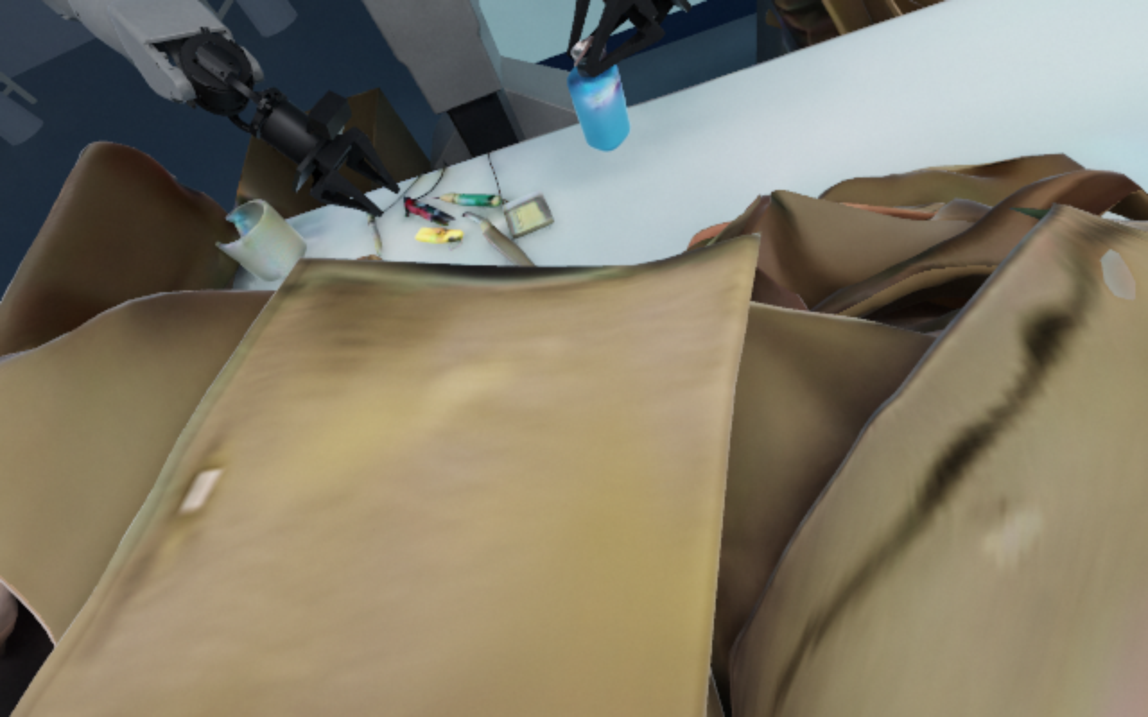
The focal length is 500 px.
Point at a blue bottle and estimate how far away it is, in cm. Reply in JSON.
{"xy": [614, 126], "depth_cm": 56.0}
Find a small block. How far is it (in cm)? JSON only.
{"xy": [531, 212], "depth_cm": 64.9}
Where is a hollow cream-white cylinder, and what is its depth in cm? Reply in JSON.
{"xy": [268, 239], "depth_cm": 72.1}
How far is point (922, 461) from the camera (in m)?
0.176
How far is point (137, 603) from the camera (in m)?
0.204
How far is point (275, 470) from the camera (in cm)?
21.9
